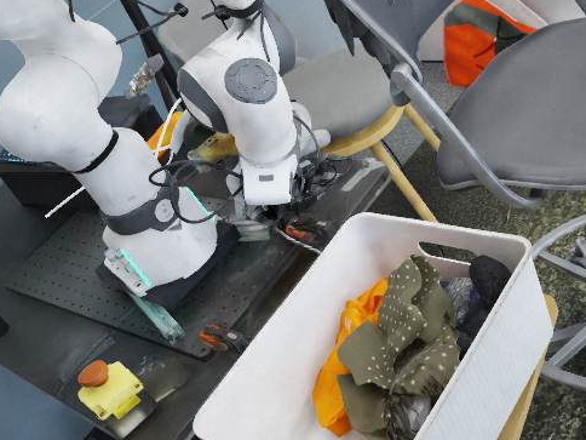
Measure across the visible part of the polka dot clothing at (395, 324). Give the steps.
Physical size ~ 16.1 cm
Opposite edges: (349, 370), (439, 282)
Apparent size = sqrt((439 - 349)**2 + (370 - 282)**2) = 126 px
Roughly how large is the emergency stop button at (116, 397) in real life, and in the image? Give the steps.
Physical size ~ 11.0 cm
Opposite edges: (87, 366), (140, 423)
Apparent size = sqrt((140 - 87)**2 + (423 - 366)**2) = 78 px
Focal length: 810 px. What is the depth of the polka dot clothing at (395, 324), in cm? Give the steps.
Depth = focal length * physical size / apparent size = 810 * 16.1 / 126 = 103.5 cm
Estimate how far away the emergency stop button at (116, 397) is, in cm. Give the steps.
Depth = focal length * physical size / apparent size = 810 * 11.0 / 78 = 114.2 cm
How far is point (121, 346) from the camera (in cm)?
129.5
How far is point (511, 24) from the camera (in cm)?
274.0
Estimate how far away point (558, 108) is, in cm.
132.4
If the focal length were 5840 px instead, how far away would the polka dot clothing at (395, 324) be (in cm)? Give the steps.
Depth = focal length * physical size / apparent size = 5840 * 16.1 / 126 = 746.2 cm
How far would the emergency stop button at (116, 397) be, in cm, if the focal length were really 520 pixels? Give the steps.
Depth = focal length * physical size / apparent size = 520 * 11.0 / 78 = 73.3 cm
